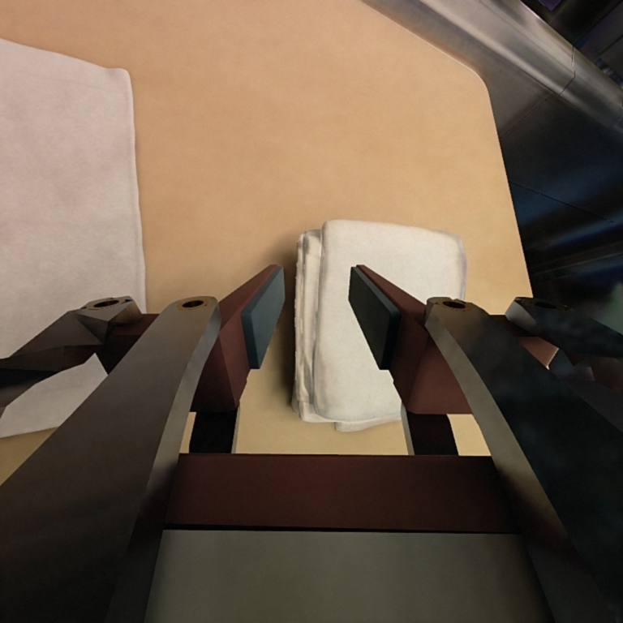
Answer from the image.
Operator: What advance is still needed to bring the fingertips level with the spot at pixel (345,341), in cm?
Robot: Looks like 2.2 cm.
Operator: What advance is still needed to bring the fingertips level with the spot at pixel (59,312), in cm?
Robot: Looks like 2.0 cm.
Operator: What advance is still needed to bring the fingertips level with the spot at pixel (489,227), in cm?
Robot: Looks like 25.9 cm.
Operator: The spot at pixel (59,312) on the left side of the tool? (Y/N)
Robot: Y
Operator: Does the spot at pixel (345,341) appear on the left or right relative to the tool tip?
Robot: Should be right.
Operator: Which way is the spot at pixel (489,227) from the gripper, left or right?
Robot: Going by the photo, right.
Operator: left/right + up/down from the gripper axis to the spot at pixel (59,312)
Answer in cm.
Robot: The gripper should go 18.4 cm to the left and 2.8 cm down.
